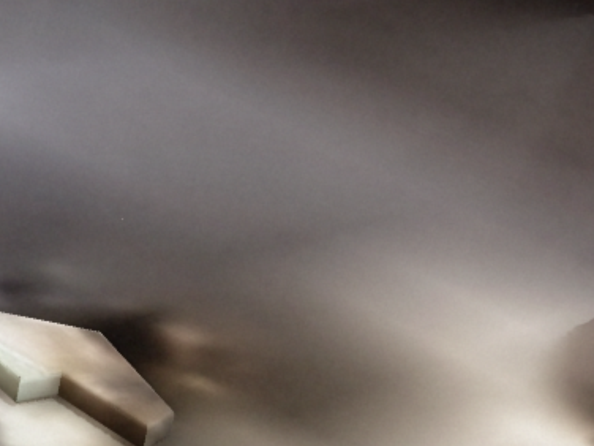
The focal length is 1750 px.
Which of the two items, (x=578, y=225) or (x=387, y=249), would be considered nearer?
(x=387, y=249)

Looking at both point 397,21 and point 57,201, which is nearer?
point 57,201

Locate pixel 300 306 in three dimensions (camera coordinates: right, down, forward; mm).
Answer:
(1, 20, 431)

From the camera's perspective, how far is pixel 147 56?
600mm

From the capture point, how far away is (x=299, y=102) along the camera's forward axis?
1.933 feet

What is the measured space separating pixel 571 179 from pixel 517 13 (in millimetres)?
227

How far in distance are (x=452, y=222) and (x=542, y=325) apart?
0.066 metres

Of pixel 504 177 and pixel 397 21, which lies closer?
pixel 504 177

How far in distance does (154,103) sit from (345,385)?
0.183 metres

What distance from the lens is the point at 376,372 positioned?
0.405 meters

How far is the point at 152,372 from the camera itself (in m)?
0.379

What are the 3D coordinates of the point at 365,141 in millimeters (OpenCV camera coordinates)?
(22, -26, 565)

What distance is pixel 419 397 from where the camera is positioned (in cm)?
39.8

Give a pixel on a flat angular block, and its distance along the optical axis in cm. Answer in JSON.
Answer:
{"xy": [2, 342], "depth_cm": 36.1}

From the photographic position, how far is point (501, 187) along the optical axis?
0.553 m

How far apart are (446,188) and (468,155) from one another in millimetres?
40

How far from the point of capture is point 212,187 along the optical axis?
494 millimetres

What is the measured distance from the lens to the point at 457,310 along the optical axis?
17.74 inches
